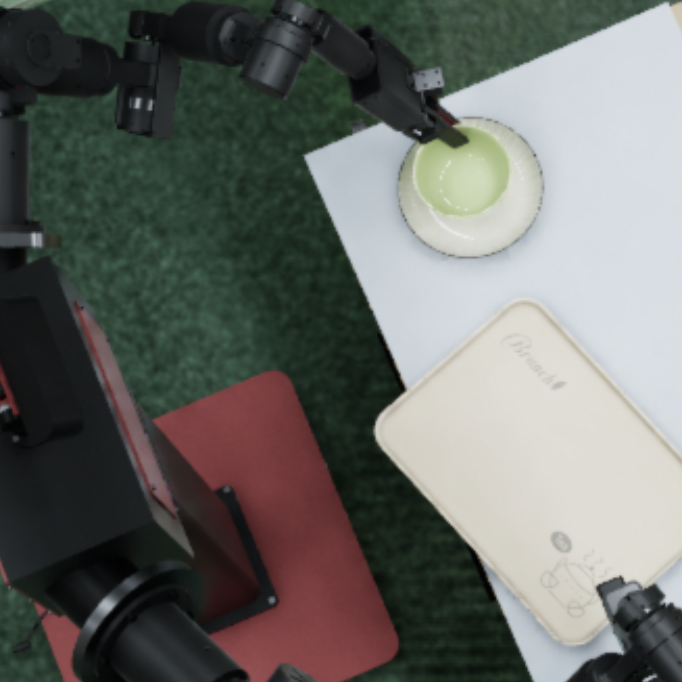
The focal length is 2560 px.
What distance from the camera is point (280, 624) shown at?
3712 mm

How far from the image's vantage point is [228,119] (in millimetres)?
3933

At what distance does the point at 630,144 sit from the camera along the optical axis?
322.2 cm

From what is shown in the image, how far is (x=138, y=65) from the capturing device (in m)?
3.106

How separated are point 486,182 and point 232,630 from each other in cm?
87.8

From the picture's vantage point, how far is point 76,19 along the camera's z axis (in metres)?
3.997

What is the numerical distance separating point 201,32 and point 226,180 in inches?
37.05

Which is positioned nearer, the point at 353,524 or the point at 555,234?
the point at 555,234

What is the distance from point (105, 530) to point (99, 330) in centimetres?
30.9

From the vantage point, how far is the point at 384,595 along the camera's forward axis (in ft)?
12.257

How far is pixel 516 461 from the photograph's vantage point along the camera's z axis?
10.299ft

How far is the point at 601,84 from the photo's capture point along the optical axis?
3.245 m

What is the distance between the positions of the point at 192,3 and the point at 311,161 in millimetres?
312

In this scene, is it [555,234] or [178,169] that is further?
[178,169]

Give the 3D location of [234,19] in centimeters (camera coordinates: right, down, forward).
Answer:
(-12.2, -36.9, 295.3)

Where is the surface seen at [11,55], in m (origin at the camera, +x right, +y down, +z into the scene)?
(-0.354, -0.307, 2.776)
